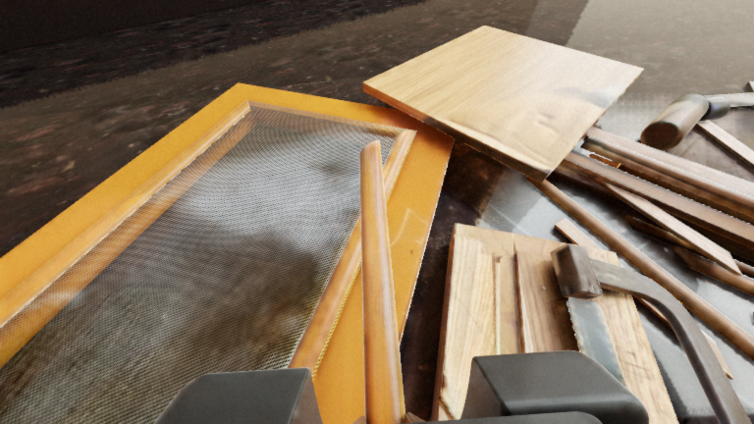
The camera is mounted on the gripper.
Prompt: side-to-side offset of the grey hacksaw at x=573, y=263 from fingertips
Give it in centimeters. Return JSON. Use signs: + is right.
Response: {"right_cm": 14.7}

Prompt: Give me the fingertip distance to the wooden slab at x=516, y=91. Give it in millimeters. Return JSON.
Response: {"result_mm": 413}

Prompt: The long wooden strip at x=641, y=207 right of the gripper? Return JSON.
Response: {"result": true}

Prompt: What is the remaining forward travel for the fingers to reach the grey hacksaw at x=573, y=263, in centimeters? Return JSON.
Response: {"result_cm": 8.0}

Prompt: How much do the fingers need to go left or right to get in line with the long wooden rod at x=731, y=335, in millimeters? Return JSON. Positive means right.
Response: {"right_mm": 295}

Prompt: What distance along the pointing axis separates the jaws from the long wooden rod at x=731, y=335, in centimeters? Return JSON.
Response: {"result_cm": 8.4}

